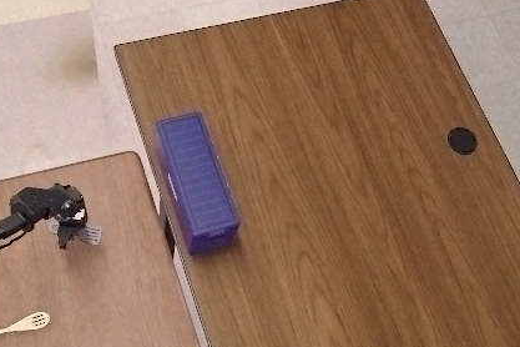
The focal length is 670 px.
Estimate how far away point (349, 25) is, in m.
1.53
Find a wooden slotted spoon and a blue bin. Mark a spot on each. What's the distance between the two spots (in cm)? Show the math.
Wooden slotted spoon: at (25, 325), depth ~ 125.4 cm
Blue bin: at (186, 159), depth ~ 120.6 cm
Difference across the image ~ 43.5 cm
Depth difference = 125.4 - 120.6 = 4.8 cm
Total distance = sqrt(difference across the image**2 + depth difference**2) = sqrt(43.5**2 + 4.8**2) = 43.8 cm
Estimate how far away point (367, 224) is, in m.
1.34
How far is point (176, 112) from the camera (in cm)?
137.2
